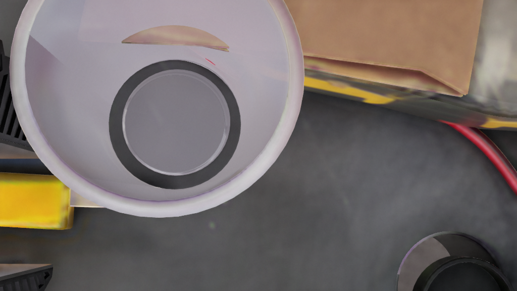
How far apart sideways are the gripper tips and the red wire near x=487, y=145, and in what direction?
=> 180 millimetres to the right
Which way, and how far, should the hand shift sideways to be centered on the point at x=281, y=218?
=> 92 millimetres to the right
In the image from the wrist camera, what shift lines the gripper up on the point at x=354, y=262?
=> 122 millimetres to the right, then 21 millimetres down
How far forward along the gripper's pointing direction does the point at x=145, y=236 sit relative to the gripper's fingertips?
=> 30 millimetres
Estimate the camera's range to the red wire near x=487, y=145.
=> 241 millimetres
How far is it, along the gripper's heading, from the fingertips to the point at x=281, y=218?
=> 38 millimetres
